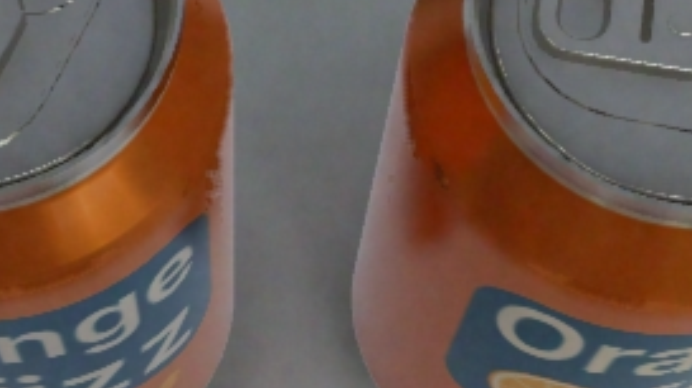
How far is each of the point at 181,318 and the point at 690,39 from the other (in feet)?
0.278

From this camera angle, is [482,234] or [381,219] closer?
[482,234]

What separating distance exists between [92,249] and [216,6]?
37mm

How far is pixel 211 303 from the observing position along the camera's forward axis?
8.86 inches

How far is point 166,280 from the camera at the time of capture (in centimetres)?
19.2

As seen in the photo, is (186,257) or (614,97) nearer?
(614,97)

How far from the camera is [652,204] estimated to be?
0.535 feet

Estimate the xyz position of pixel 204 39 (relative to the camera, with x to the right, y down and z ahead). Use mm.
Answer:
(-18, -20, 178)

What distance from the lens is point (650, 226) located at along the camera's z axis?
0.168 meters

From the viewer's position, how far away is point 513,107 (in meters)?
0.167

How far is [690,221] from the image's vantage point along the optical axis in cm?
16.5

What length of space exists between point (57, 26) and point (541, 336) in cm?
7.6

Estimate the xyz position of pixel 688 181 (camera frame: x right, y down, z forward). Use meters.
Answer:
(0.040, -0.002, 0.170)

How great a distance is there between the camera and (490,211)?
175 millimetres

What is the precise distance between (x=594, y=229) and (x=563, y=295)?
1.2 centimetres

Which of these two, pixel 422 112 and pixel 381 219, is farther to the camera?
pixel 381 219

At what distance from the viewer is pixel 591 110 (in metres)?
0.173
